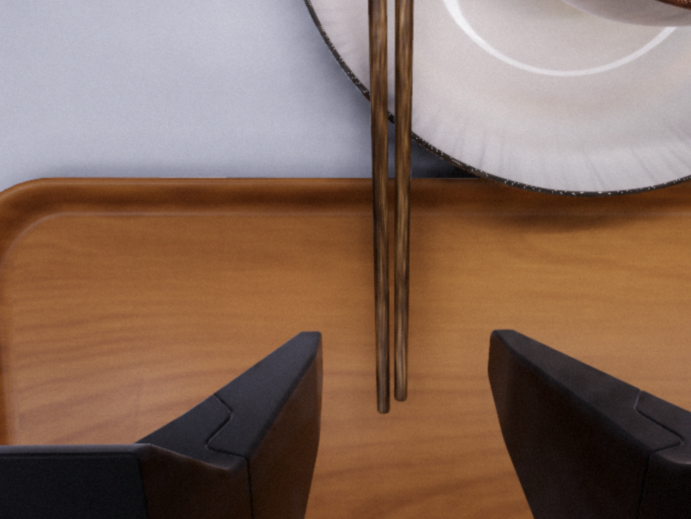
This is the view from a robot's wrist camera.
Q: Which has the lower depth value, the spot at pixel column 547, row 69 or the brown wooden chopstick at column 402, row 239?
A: brown wooden chopstick at column 402, row 239
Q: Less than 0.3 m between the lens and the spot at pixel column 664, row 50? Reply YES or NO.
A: YES
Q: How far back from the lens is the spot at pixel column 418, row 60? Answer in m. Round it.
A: 0.17
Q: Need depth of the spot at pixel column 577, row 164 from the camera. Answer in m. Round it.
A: 0.17
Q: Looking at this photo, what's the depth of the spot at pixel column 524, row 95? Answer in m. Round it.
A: 0.18
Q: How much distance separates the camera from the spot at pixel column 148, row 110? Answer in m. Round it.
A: 0.19
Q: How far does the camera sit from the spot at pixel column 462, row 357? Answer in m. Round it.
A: 0.19
